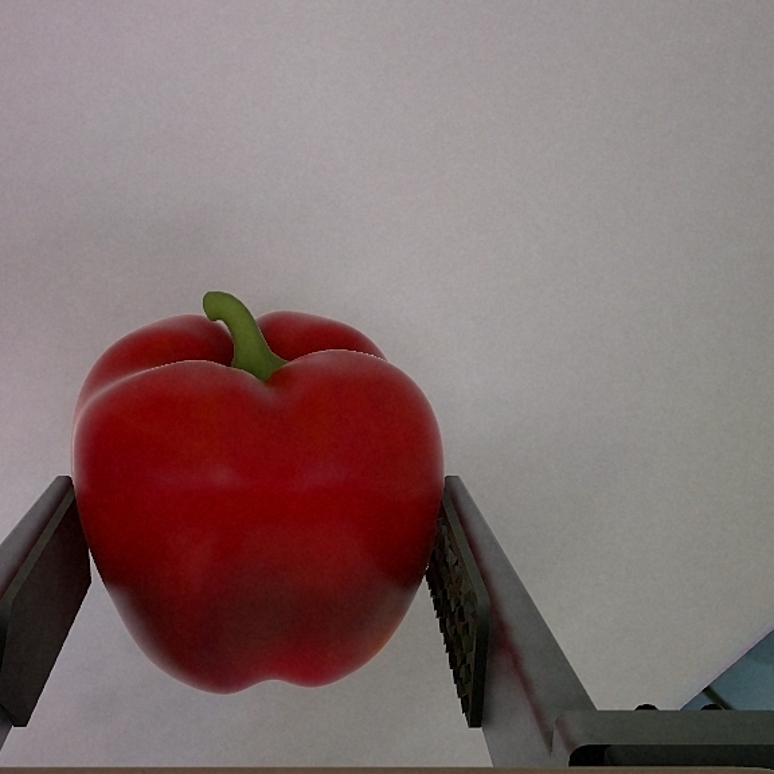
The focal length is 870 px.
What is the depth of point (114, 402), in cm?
16.2
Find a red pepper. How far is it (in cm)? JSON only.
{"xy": [221, 489], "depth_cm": 15.1}
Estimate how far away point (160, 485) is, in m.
0.15
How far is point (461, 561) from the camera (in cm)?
15.3
